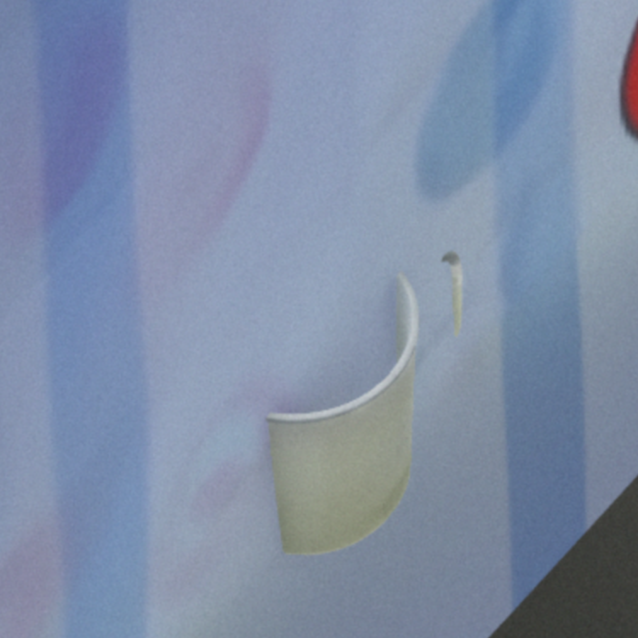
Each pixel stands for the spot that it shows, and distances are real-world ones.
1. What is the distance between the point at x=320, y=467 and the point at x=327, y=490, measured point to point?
0.02 meters
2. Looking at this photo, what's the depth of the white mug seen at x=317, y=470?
2.02 meters
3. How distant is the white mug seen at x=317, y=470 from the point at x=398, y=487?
0.06 meters
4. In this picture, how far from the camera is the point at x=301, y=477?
2.03 meters
